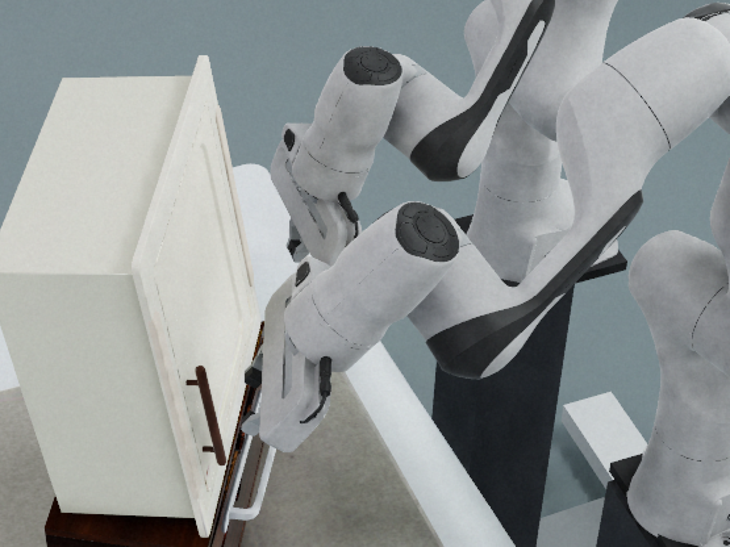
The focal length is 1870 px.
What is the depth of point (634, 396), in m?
3.650
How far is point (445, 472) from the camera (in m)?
2.414
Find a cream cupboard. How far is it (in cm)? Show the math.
Location: (149, 351)
Edges: (79, 77), (167, 516)
Size in pixels = √((167 − 79)² + (516 − 77)²) = 448 px
Physical size ≈ 47.9 cm
Depth = focal length × physical size / size in pixels = 1870 × 47.9 / 448 = 199.9 cm
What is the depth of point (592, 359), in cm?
372.6
